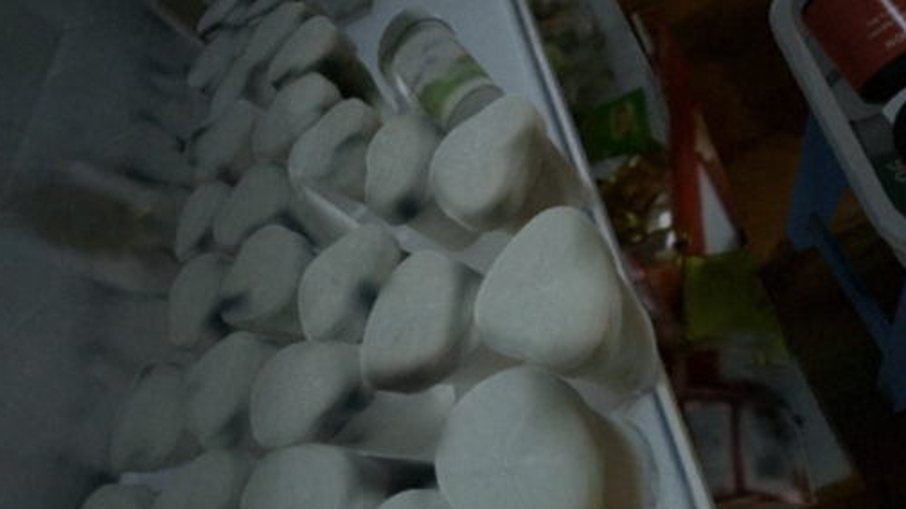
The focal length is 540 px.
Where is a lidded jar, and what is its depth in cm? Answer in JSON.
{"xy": [561, 265], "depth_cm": 17.9}
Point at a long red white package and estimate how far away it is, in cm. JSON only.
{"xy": [725, 229], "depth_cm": 74.1}
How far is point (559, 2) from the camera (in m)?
1.095
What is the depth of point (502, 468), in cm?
16.2
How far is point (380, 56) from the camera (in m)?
0.339
